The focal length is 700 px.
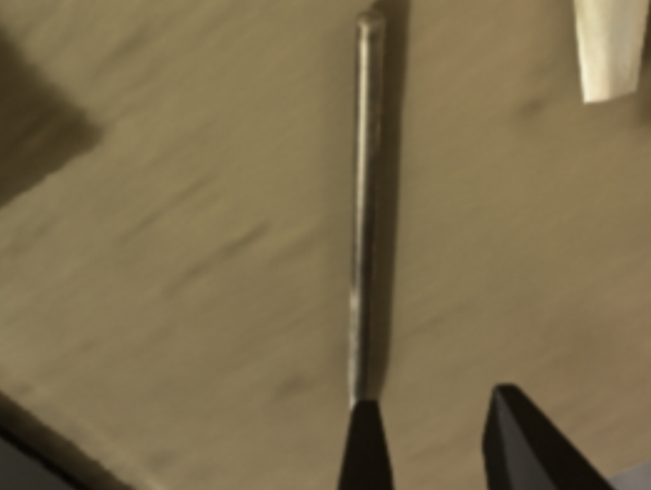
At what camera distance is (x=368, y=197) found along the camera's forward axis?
131mm

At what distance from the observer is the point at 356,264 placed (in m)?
0.140

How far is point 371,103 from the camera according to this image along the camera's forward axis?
0.119 metres

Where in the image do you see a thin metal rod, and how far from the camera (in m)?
(361, 332), 0.150 m

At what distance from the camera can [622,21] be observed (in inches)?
4.42
